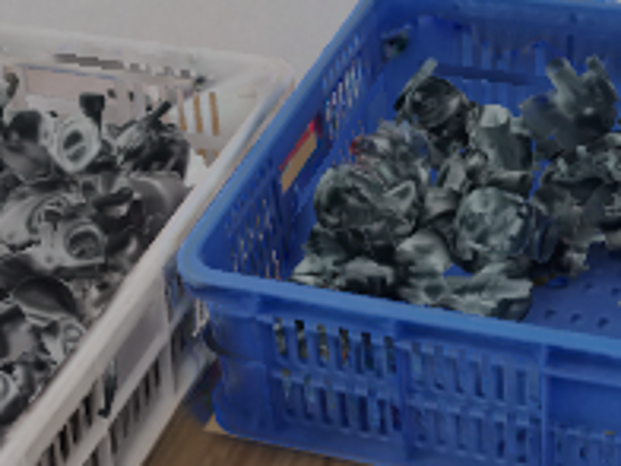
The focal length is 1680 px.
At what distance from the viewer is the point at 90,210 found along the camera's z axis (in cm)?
117.1

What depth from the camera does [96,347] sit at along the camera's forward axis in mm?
1016

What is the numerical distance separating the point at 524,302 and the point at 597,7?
0.835ft

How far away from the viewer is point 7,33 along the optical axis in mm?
1352

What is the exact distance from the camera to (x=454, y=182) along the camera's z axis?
128.5cm

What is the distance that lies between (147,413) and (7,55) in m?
0.372

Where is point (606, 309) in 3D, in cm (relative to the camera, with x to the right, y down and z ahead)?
(21.4, 5.5, 121.6)

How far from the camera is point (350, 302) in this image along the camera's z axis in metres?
1.028

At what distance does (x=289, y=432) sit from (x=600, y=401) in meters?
0.222

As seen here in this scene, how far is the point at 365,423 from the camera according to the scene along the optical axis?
1.104 m

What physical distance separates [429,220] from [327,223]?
0.085 meters

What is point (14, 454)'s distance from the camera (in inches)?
37.03

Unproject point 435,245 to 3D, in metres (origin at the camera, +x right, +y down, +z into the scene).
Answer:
(0.090, 0.009, 1.209)

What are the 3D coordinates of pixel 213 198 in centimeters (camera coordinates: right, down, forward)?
(-6.6, -2.4, 114.9)

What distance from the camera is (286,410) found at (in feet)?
3.691

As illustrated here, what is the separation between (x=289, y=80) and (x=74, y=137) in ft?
0.539

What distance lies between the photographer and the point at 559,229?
1219 millimetres
